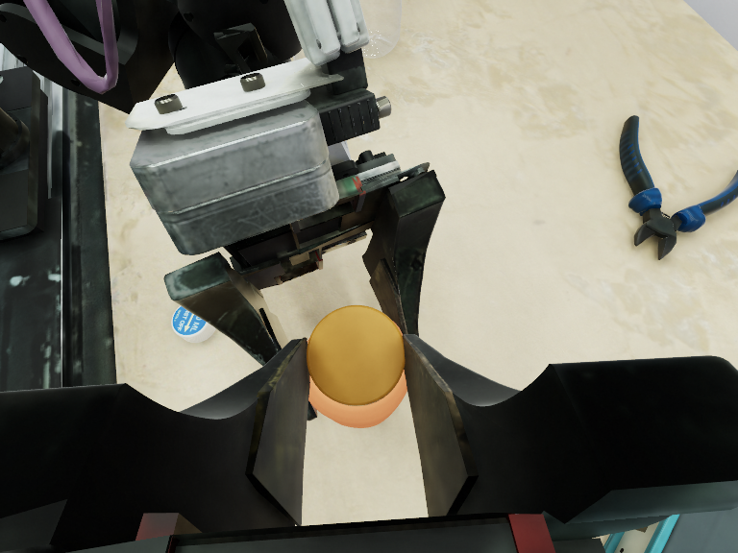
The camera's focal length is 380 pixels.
**Question:** Could you check which is nearer to the camera, the orange bottle cap at pixel column 359, row 357 or point column 440, row 377?
**Answer:** point column 440, row 377

**Question:** From where the camera sits, does point column 246, row 461 lie nearer than point column 709, row 402? Yes or no?
**Answer:** no

**Question:** Are the camera and point column 1, row 354 separated by more than 48 centimeters? Yes or no?
**Answer:** no

**Question:** between point column 518, row 91 and point column 209, row 319 which is further from camera
**Answer:** point column 518, row 91

**Question:** Let me know the depth of point column 516, row 251. Answer in centimetres.
**Answer:** 32.6 centimeters

**Question:** In three-dimensional space, how far apart are point column 518, row 91 and the orange bottle cap at pixel column 359, row 357? Answer in centimetres.
**Answer:** 38.0 centimeters

**Question:** Could you tell me how far apart point column 1, row 354 and point column 709, row 402 really are? Answer in centimetres.
**Answer:** 40.7 centimeters

